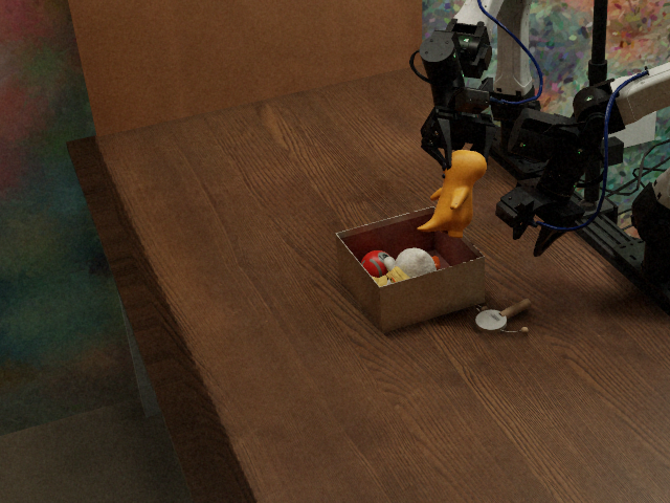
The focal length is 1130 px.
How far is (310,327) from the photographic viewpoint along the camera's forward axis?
1.885m

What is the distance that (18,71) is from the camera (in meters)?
2.447

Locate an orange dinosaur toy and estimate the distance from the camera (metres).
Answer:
[469, 166], 1.760 metres

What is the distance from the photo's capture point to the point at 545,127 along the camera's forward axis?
68.15 inches

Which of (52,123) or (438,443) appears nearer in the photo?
(438,443)

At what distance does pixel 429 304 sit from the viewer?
6.106ft

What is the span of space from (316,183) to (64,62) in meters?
0.643

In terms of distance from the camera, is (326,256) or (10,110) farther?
(10,110)

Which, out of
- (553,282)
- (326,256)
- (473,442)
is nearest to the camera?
(473,442)

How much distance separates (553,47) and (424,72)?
1.264 ft

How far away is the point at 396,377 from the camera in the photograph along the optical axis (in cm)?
175.6

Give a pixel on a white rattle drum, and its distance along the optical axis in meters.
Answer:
[498, 323], 1.836 meters

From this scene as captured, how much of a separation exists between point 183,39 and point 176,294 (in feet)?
2.501

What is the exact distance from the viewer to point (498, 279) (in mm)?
1962

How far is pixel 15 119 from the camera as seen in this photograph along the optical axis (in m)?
2.496

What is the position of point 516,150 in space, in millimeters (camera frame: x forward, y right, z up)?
(1748, 279, 155)

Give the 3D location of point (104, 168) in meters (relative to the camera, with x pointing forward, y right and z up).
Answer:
(2.437, -0.498, 0.179)

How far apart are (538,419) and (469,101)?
1.609 feet

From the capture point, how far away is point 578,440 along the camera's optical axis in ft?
5.271
